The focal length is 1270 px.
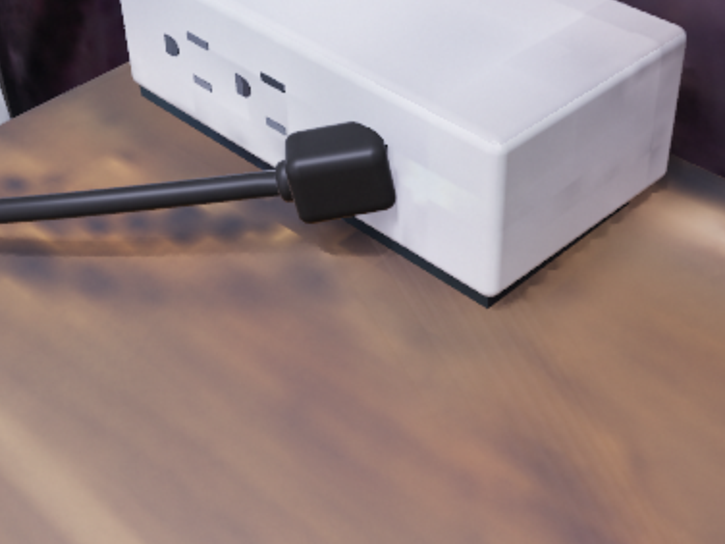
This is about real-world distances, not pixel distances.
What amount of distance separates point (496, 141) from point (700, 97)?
0.08m

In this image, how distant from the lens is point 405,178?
294 mm

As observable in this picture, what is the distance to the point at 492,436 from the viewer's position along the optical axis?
0.881 ft

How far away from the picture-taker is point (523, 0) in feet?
1.03

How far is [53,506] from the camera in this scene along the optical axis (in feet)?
0.85

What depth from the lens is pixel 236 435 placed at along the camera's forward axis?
27.2 centimetres

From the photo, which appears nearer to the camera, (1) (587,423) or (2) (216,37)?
(1) (587,423)

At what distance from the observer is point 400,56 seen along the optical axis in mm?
294

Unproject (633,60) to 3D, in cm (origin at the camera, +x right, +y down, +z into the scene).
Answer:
(6.2, -4.9, 29.1)

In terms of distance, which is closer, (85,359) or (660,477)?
(660,477)

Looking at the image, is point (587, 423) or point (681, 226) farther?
point (681, 226)

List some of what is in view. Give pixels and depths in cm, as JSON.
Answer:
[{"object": "white power outlet box", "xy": [521, 68], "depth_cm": 28.9}]

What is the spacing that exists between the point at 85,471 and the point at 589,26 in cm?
15.5

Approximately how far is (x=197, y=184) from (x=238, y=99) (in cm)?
4.1

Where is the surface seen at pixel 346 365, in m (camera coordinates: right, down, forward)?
(-0.004, 0.021, 0.286)

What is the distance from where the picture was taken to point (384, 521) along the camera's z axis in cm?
25.3

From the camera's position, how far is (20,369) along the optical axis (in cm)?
29.0

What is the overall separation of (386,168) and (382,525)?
84 millimetres
